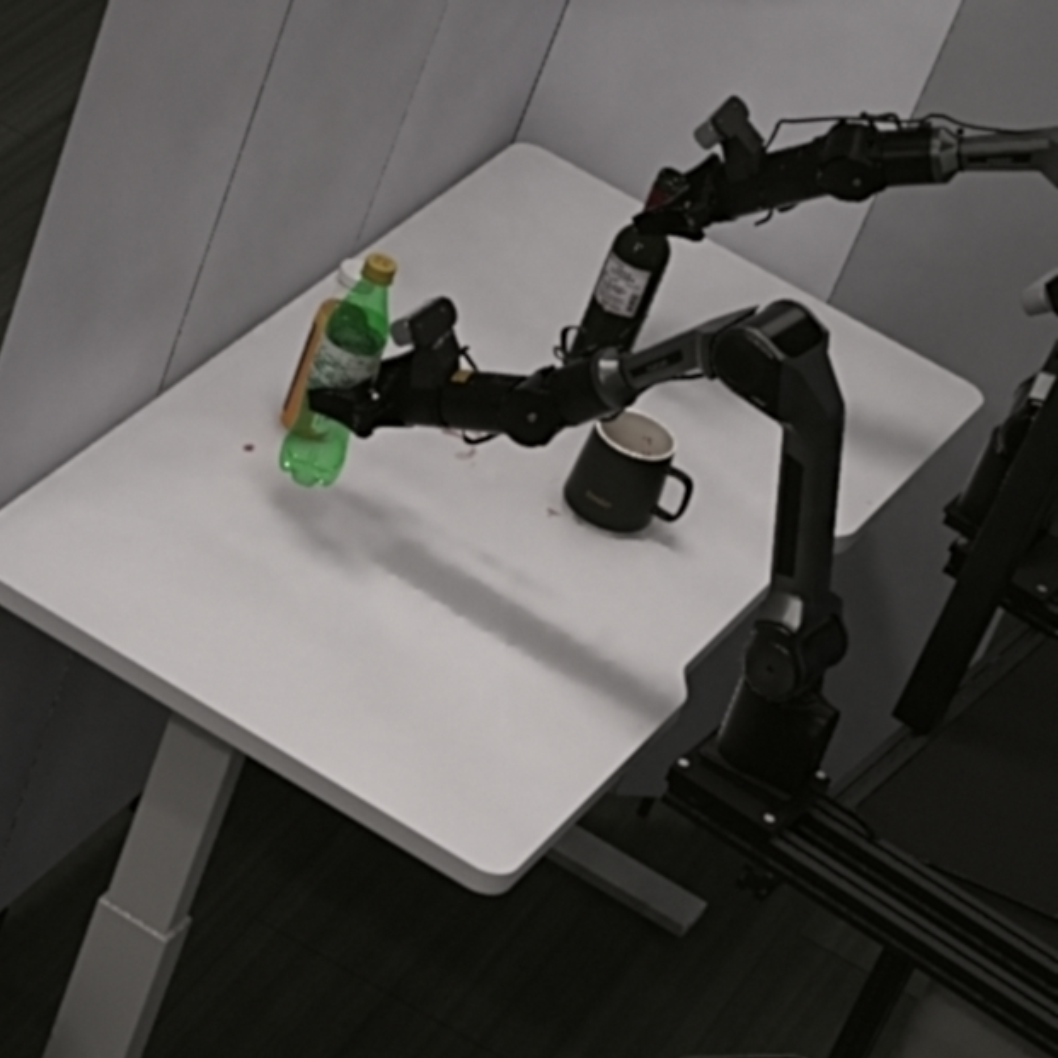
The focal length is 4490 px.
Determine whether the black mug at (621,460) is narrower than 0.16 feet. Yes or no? No.
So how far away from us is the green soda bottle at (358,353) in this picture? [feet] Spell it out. Fourteen feet.
